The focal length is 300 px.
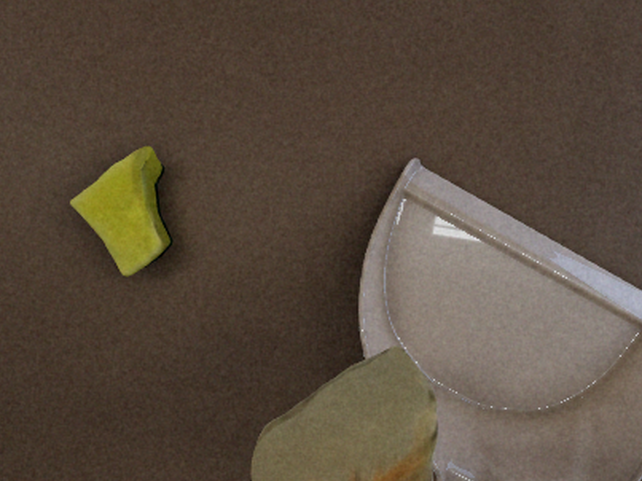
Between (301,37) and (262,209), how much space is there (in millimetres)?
131

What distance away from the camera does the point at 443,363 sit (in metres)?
0.209

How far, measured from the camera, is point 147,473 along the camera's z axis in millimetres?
212

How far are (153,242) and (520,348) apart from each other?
27.1 cm

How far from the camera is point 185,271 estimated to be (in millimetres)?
225

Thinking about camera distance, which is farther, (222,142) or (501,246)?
(222,142)

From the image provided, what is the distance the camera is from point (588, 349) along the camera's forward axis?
0.205 metres

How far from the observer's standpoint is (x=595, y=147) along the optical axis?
0.731 feet

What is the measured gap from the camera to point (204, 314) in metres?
0.221

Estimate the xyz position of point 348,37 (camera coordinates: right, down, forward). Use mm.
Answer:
(22, -149, 237)

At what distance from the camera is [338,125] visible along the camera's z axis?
23.1cm

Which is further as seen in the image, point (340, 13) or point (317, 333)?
point (340, 13)

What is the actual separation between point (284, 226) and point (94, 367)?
17.0 cm

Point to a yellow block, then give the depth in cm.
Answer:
(120, 211), 20.9 cm

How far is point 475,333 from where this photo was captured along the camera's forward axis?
0.210 m

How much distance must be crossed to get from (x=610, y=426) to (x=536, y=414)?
0.043 metres

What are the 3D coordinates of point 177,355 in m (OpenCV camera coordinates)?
(-0.103, 0.086, 0.219)
